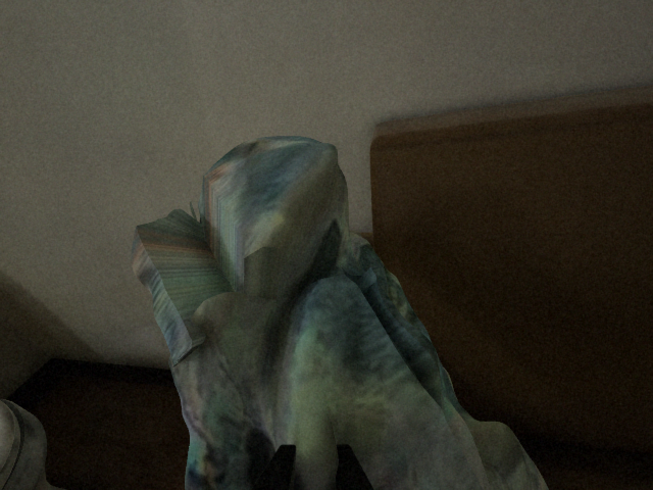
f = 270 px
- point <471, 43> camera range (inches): 13.2
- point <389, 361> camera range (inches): 3.7
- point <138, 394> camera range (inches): 41.2
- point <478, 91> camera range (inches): 14.2
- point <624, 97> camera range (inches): 11.3
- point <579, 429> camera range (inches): 13.8
